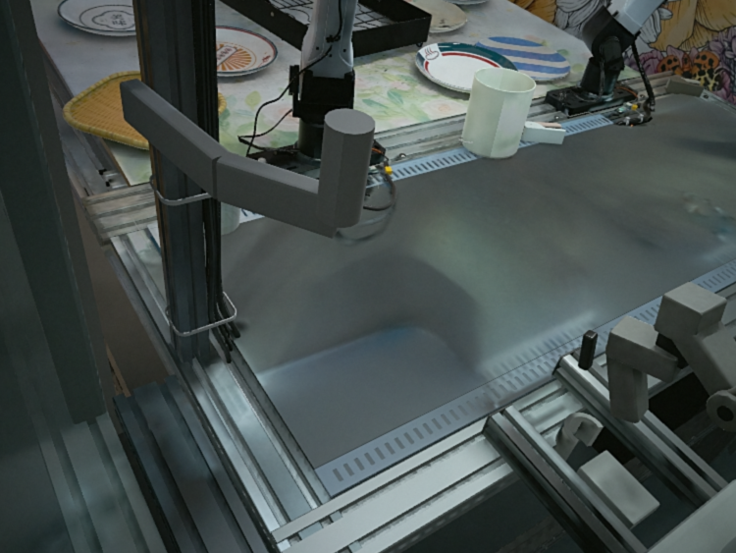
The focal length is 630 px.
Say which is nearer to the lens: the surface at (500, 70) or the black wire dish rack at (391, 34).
surface at (500, 70)

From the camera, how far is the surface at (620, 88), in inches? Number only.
48.4

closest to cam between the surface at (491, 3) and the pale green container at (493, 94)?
pale green container at (493, 94)

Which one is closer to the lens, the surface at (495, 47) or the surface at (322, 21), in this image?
surface at (322, 21)

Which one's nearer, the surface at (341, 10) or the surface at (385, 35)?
surface at (341, 10)

